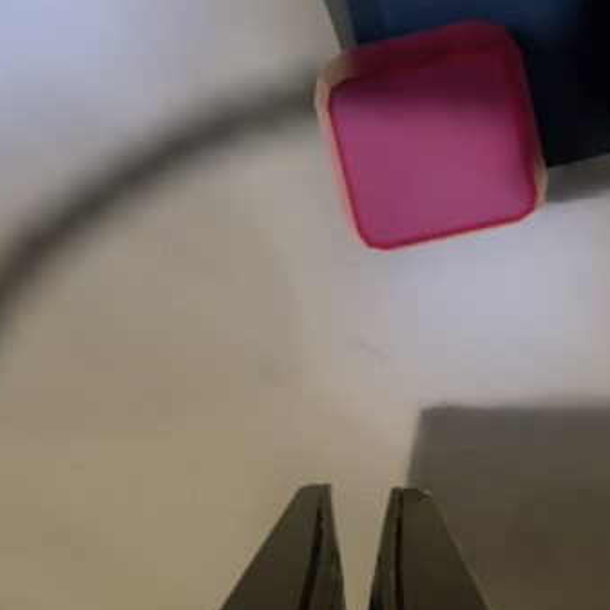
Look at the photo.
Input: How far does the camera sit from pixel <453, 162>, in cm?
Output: ~7 cm.
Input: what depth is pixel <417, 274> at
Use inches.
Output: ~5 in.
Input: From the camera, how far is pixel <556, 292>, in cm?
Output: ~12 cm.
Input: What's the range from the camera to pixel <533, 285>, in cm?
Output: ~12 cm.
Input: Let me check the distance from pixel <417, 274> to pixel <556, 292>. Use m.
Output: ~0.02 m.
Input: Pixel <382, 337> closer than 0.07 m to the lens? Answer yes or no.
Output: No.
